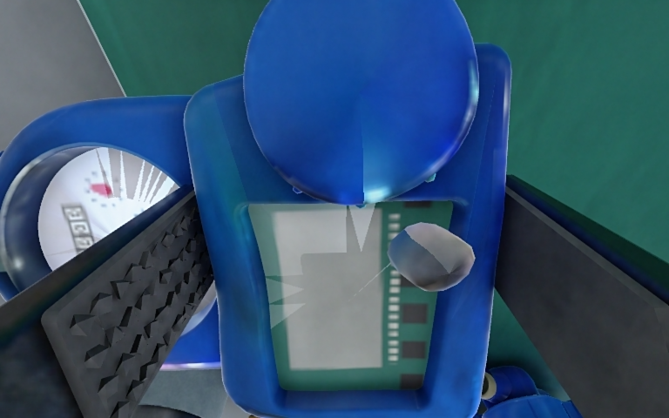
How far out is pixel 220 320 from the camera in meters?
0.09

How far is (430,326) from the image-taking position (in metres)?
0.09

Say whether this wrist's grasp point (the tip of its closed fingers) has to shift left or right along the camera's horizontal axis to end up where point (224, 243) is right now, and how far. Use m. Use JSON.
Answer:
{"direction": "left", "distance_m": 0.029}

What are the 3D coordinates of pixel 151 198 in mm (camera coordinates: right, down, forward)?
(-56, -3, 102)

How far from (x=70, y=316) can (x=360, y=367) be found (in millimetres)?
73

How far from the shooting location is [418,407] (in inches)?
3.63

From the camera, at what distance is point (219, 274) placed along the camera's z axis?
0.08 meters

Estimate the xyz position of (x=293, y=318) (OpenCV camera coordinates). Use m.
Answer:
(-0.011, 0.030, 0.091)

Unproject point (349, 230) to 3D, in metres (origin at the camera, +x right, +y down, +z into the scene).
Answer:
(0.004, 0.005, 0.084)

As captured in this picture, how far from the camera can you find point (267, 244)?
84 millimetres

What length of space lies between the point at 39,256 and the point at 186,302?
0.223 ft

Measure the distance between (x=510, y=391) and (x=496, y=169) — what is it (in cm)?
43.9

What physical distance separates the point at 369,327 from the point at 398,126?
5.8 centimetres

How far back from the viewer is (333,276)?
88 millimetres

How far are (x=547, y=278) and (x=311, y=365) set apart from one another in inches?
2.56

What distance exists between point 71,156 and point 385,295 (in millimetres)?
96

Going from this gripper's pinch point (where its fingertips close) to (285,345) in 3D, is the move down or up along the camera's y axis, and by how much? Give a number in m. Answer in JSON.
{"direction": "down", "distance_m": 0.033}

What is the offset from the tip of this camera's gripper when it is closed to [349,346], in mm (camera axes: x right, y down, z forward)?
(1, 34, 3)

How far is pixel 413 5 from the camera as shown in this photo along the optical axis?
52 millimetres

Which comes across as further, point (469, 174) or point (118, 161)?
point (118, 161)

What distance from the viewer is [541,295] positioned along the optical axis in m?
0.06

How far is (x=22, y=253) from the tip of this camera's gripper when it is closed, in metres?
0.10

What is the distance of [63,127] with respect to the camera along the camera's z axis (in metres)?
0.09

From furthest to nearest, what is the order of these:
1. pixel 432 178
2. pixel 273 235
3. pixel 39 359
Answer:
pixel 273 235, pixel 432 178, pixel 39 359

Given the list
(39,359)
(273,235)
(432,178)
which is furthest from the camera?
(273,235)

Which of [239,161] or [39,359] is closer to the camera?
[39,359]
